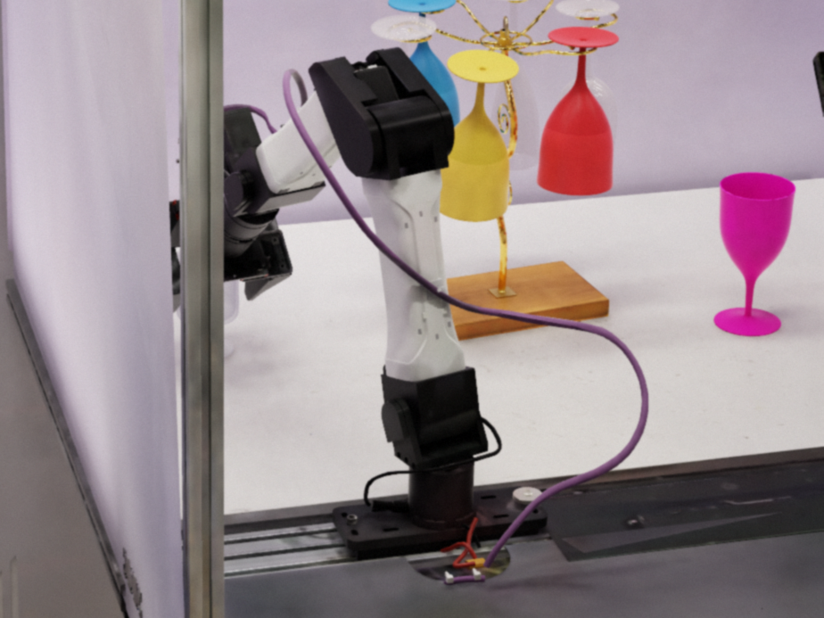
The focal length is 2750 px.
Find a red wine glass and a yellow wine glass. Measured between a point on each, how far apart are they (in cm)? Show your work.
Red wine glass: at (574, 140), depth ~ 294.2 cm
Yellow wine glass: at (473, 180), depth ~ 291.6 cm
Difference in the image plane ~ 11.8 cm
Depth difference = 294.2 - 291.6 = 2.6 cm
Total distance = sqrt(difference in the image plane**2 + depth difference**2) = sqrt(11.8**2 + 2.6**2) = 12.1 cm
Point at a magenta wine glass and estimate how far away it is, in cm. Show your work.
Position in the image: (755, 210)
Edge pixels: (750, 336), (758, 172)
Size in the image = sqrt((758 - 750)**2 + (336 - 172)**2) = 164 px
Actual size ~ 18.4 cm
Distance = focal length * actual size / size in the image = 2750 * 18.4 / 164 = 308.5 cm
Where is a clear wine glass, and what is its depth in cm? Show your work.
Position in the image: (591, 4)
Edge pixels: (555, 7), (619, 7)
Size in the image = 619 - 555 = 64 px
Actual size ~ 7.0 cm
Distance = focal length * actual size / size in the image = 2750 * 7.0 / 64 = 300.8 cm
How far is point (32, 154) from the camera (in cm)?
303.0
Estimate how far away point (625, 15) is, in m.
3.361
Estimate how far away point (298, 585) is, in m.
2.546
